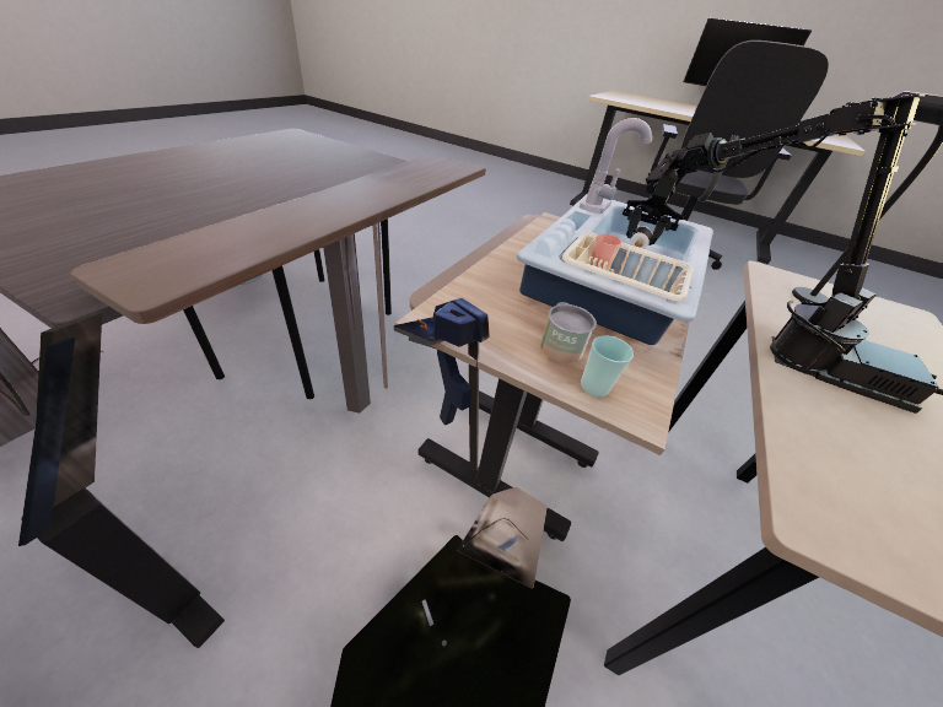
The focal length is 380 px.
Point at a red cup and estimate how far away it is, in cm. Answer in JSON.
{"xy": [605, 252], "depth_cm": 61.4}
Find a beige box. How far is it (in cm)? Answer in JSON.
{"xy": [512, 551], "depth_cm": 81.2}
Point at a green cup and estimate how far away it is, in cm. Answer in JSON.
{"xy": [608, 365], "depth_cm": 44.7}
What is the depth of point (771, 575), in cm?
45.8
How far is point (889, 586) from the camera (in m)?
0.38
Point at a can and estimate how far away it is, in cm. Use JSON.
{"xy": [558, 347], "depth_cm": 51.9}
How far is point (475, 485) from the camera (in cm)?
107.8
